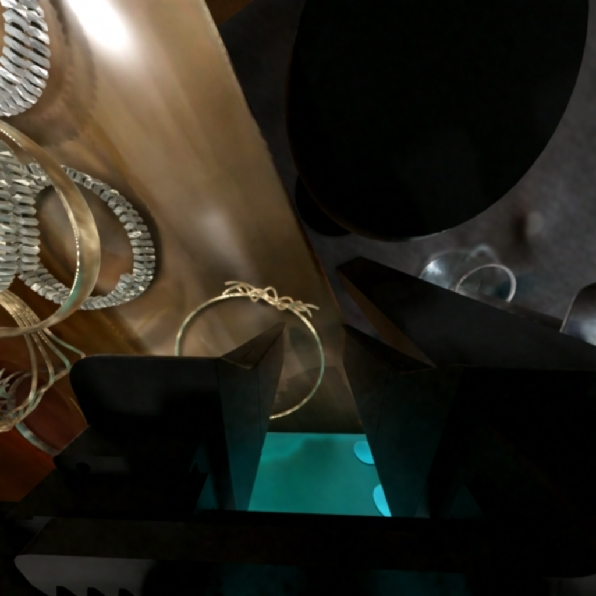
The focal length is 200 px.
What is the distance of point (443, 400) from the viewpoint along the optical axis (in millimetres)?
39

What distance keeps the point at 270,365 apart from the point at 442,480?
0.055 meters

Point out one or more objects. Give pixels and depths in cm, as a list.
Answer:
- gold wavy bangle [9,419]: 10.3 cm
- silver beaded coil bracelet [132,287]: 9.9 cm
- thin knotted hoop bangle [273,300]: 10.3 cm

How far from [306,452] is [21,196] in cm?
17.9

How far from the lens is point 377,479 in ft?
0.355

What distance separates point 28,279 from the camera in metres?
0.094

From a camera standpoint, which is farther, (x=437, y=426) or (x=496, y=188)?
(x=496, y=188)

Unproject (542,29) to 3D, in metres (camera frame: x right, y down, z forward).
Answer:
(0.302, -0.331, 0.242)

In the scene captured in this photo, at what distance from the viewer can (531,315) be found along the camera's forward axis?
2.194 ft

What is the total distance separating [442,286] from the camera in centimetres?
103.7

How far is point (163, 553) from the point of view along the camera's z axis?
0.072 feet

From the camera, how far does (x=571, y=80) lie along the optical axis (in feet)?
0.847

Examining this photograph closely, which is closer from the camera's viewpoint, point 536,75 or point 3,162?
point 3,162

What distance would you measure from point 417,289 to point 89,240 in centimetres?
54.1

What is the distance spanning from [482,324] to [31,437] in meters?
0.505

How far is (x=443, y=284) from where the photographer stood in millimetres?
1034

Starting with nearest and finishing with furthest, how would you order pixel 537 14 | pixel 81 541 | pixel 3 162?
pixel 81 541, pixel 3 162, pixel 537 14

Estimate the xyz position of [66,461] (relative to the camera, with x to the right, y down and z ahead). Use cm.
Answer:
(-4.0, 2.9, 3.4)
